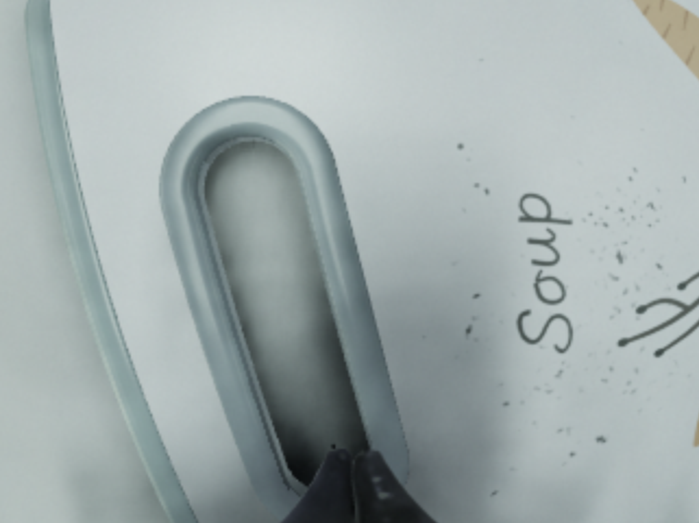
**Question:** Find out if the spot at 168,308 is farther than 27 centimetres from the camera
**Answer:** no

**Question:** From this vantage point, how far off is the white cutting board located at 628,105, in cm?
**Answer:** 11.4 centimetres

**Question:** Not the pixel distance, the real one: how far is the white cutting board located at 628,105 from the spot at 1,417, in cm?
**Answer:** 20.1 centimetres

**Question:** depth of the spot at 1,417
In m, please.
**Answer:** 0.121 metres

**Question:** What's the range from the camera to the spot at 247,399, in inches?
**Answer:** 4.4 inches

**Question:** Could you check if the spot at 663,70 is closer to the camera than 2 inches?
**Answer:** no

